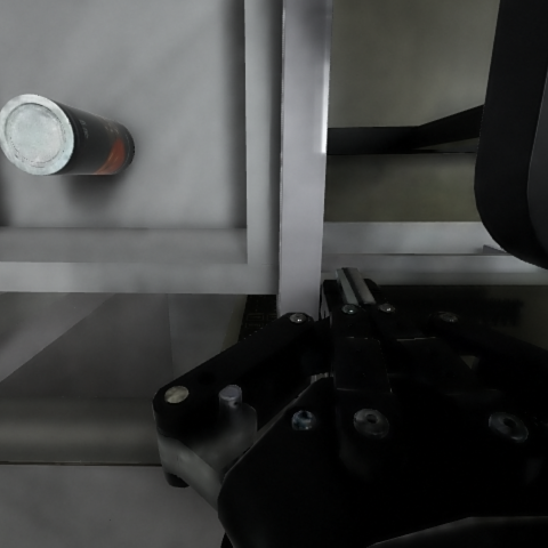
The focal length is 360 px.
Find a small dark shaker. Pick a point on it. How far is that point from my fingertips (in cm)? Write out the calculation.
Where the fingertips would meet: pixel (344, 286), depth ≈ 16.9 cm
Small dark shaker: pixel (114, 142), depth ≈ 24.1 cm
Ahead = object depth − fingertip depth = 24.1 − 16.9 = 7.2 cm
Right of the fingertips ≈ -13.9 cm
Down from the fingertips ≈ -9.5 cm
Total distance = √(ahead² + right² + down²) = √(7.2² + (-13.9)² + (-9.5)²) = 18.3 cm
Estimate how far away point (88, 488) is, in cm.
12.9
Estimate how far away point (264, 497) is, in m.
0.065
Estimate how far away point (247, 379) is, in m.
0.096
